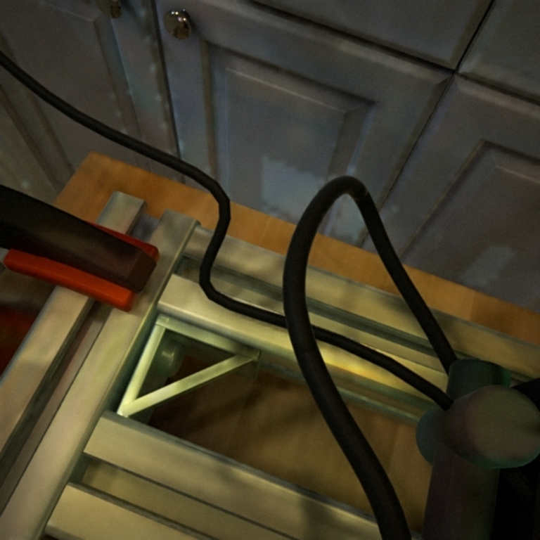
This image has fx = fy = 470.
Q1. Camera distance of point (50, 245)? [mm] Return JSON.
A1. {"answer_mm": 150}

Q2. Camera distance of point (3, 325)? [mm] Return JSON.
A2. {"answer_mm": 199}

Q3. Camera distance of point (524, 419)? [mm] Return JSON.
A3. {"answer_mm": 124}

